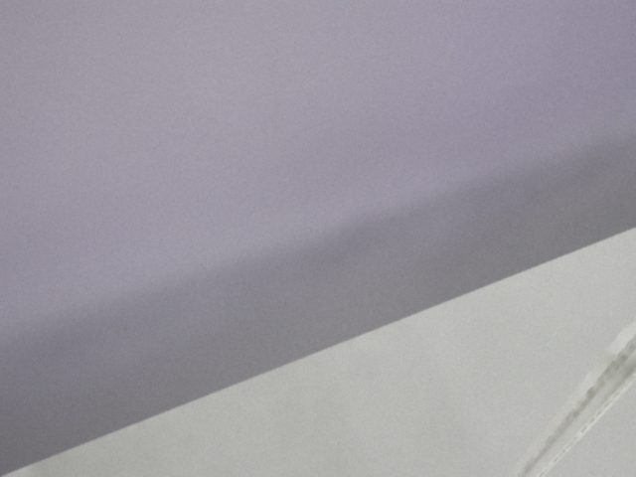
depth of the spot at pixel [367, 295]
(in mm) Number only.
165
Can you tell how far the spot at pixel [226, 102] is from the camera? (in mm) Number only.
96
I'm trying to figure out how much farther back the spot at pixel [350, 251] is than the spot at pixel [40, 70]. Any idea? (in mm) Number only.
66
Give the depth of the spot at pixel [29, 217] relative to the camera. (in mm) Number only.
95
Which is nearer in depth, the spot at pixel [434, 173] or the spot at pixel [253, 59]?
spot at pixel [253, 59]
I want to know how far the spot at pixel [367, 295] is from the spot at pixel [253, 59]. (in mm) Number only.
96
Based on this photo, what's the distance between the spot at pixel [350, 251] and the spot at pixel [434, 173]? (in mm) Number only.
34
